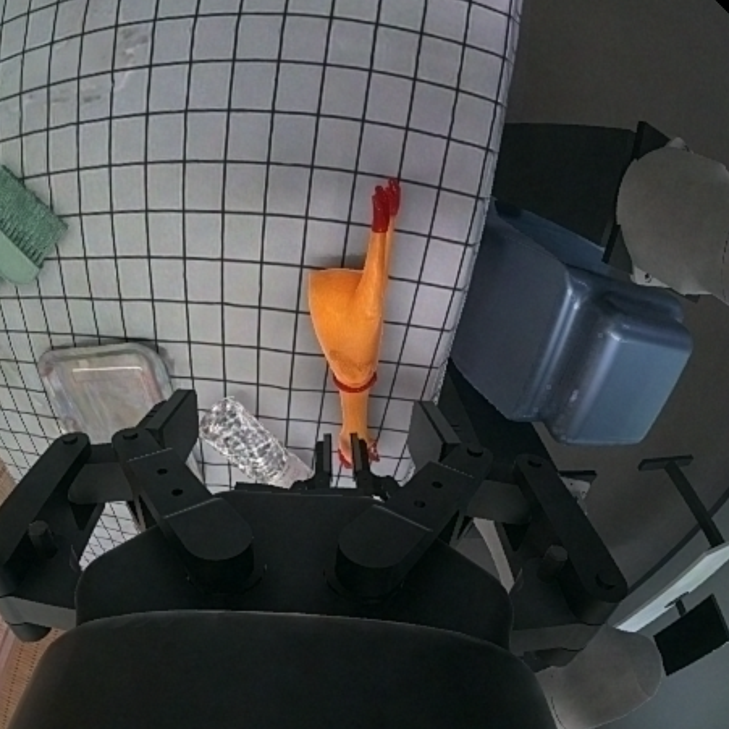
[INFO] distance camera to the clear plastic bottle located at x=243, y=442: 39.1 centimetres
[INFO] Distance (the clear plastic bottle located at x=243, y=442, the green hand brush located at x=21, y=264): 32.6 centimetres
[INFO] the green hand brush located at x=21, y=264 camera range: 28.6 centimetres
